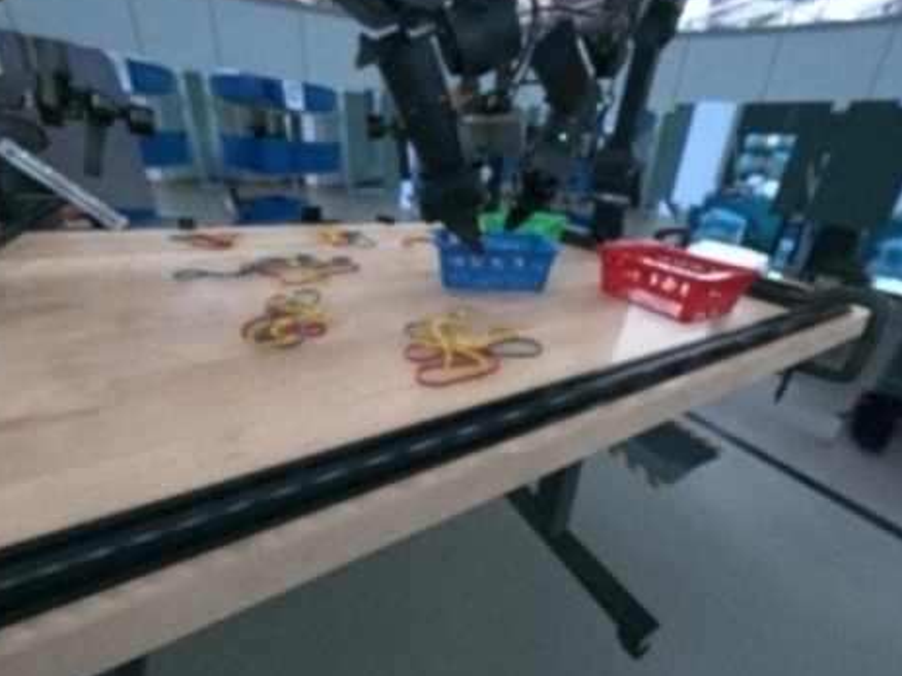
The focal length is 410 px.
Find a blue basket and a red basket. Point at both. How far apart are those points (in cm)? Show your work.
Blue basket: at (533, 274), depth ≈ 49.8 cm
Red basket: at (691, 305), depth ≈ 42.9 cm
Offset in the image plane ≈ 16.2 cm
Depth offset = 49.8 − 42.9 = 6.9 cm
Straight-line distance = √(offset in the image plane² + depth offset²) = √(16.2² + 6.9²) = 17.6 cm
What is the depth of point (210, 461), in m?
0.21
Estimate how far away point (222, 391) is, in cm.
27.3
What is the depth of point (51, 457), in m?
0.21
